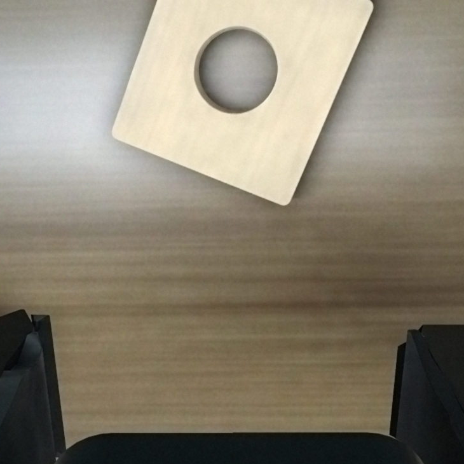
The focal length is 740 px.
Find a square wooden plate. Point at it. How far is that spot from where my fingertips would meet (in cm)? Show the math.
Where the fingertips would meet: at (228, 378), depth: about 11.5 cm
Square wooden plate: at (301, 33), depth: about 15.7 cm
Ahead = object depth - fingertip depth = 15.7 - 11.5 = 4.2 cm
Right of the fingertips: about 1.6 cm
Down from the fingertips: about -6.5 cm
Total distance = sqrt(ahead^2 + right^2 + down^2) = sqrt(4.2^2 + 1.6^2 + (-6.5)^2) = 7.9 cm
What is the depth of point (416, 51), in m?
0.165
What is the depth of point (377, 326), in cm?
18.0
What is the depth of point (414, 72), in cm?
16.6
